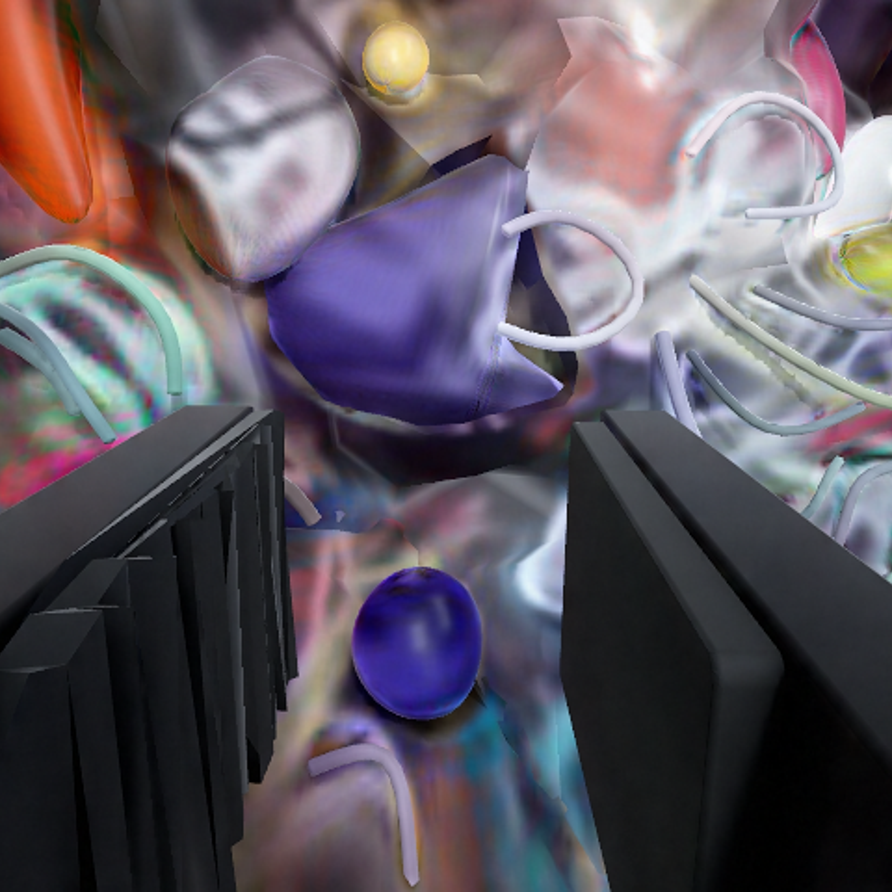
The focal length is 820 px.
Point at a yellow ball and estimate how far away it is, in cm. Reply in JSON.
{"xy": [400, 41], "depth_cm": 12.6}
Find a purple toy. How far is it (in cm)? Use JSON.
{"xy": [437, 352], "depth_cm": 12.3}
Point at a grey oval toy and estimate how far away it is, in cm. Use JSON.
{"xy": [257, 171], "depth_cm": 11.9}
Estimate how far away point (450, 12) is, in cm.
13.1
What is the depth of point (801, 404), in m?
0.14
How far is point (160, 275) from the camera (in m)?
0.12
